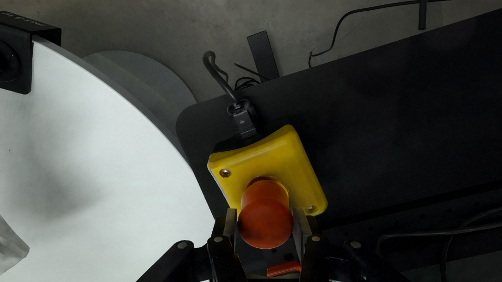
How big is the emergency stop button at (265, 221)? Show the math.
True size ~ 4.6 cm
Opposite edges: (265, 181), (265, 249)
Size in the image = 249 - 181 = 68 px
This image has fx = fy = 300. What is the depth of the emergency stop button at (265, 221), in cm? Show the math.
Depth = focal length * true size / size in the image = 300 * 4.6 / 68 = 20.3 cm
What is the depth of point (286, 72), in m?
1.099
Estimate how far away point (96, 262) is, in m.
0.541
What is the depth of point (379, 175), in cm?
29.6
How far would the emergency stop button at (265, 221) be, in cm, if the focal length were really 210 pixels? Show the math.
Depth = focal length * true size / size in the image = 210 * 4.6 / 68 = 14.2 cm
